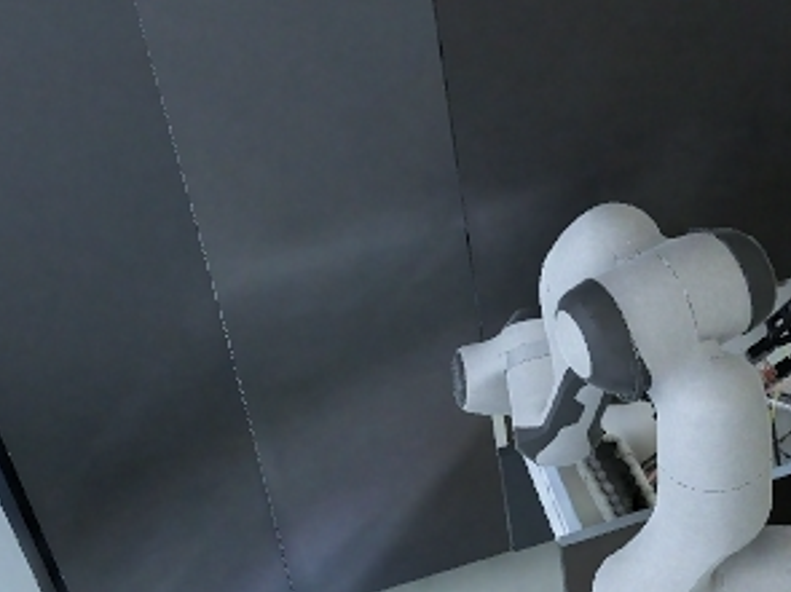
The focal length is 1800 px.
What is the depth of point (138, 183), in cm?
192.9
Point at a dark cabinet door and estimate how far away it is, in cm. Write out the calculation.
Location: (333, 137)
Endpoints: (186, 187), (447, 117)
Span in pixels = √((447 - 186)² + (187 - 117)²) = 270 px
Physical span ≈ 29.4 cm
Depth = focal length × physical span / span in pixels = 1800 × 29.4 / 270 = 196.0 cm
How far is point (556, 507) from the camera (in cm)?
229.4
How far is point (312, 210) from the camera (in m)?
2.041
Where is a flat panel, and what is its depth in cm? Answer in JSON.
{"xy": [57, 199], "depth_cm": 190.6}
